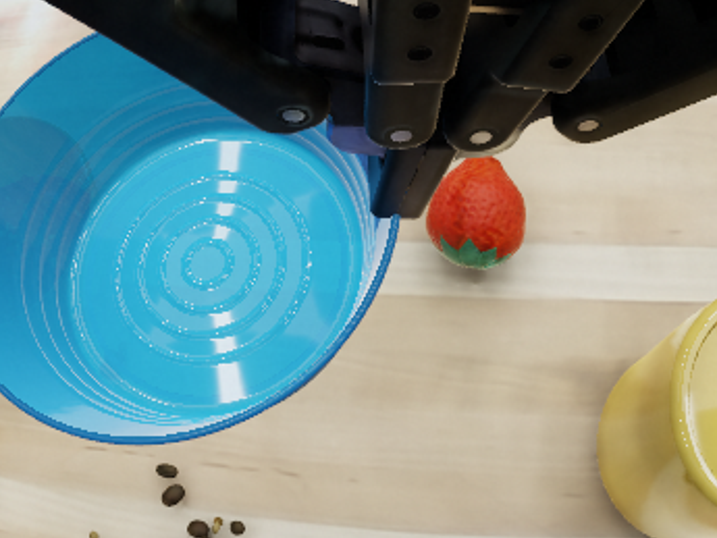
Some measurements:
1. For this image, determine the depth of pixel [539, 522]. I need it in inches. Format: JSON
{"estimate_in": 11.8}
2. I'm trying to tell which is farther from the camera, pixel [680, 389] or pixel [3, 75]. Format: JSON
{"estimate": "pixel [3, 75]"}
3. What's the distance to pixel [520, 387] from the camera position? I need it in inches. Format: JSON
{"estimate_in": 12.7}
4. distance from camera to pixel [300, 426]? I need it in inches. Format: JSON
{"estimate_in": 12.9}
